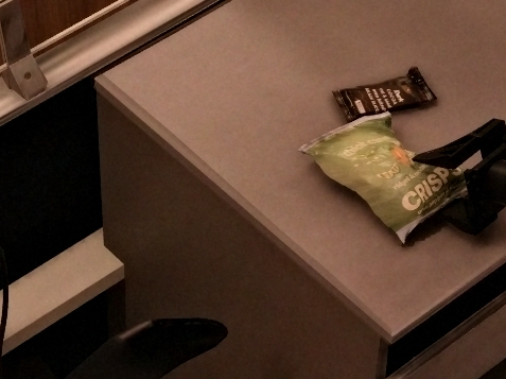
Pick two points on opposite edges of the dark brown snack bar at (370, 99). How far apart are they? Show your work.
Real size ≈ 13.5 cm
Endpoints: (340, 109), (426, 83)
Size in pixels = √((426 - 340)² + (109 - 83)²) = 90 px
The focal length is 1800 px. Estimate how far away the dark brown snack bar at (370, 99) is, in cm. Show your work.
Distance = focal length · real size / size in pixels = 1800 · 13.5 / 90 = 270.0 cm
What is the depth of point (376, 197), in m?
2.425
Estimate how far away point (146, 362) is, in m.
2.385
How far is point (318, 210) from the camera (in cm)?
245.8
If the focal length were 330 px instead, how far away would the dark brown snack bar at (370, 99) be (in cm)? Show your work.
Distance = focal length · real size / size in pixels = 330 · 13.5 / 90 = 49.5 cm
